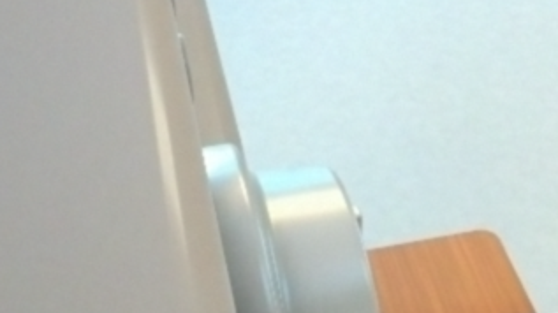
Given 20 centimeters, is the point at (321, 301) nearer the camera than that? yes
Compared with the point at (20, 291), is the point at (205, 150) closer to the camera? no
what depth is the point at (324, 208) at
Roughly is fine. It's roughly 13 centimeters from the lens.
what depth is the point at (178, 71) at
Roughly is fine. I'd estimate 9 centimeters.
Tell which is farther away: the point at (76, 171) or the point at (428, 301). The point at (428, 301) is further away.
distance from the point at (20, 291) to the point at (321, 301)? Roughly is fine. Somewhere around 5 centimeters.
